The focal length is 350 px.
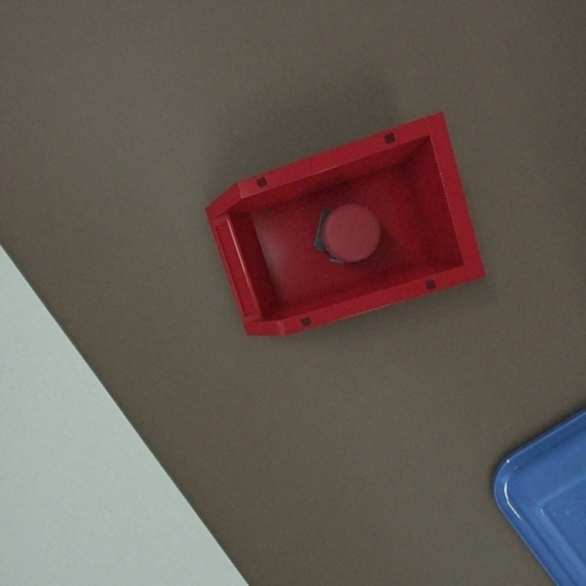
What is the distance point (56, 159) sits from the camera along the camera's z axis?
0.32 metres

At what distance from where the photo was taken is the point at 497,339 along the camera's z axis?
0.31 meters

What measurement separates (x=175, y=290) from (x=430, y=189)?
233mm

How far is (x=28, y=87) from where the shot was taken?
315 millimetres

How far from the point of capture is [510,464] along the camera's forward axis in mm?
322

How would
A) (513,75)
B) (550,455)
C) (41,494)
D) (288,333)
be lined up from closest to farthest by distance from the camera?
(288,333) < (513,75) < (550,455) < (41,494)

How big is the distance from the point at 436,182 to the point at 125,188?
264 millimetres

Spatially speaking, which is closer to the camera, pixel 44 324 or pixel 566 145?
pixel 566 145

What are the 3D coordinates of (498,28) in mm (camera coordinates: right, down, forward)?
(166, -213, 282)

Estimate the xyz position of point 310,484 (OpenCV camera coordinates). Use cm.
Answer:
(1.8, 18.8, 34.1)

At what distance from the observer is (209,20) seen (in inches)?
11.65

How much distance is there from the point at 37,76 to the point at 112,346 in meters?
0.25

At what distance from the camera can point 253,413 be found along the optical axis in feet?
1.10

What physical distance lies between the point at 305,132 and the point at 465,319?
21.6 cm

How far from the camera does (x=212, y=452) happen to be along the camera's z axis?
344mm

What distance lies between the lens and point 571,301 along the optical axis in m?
0.30

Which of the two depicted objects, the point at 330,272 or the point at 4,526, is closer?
the point at 330,272
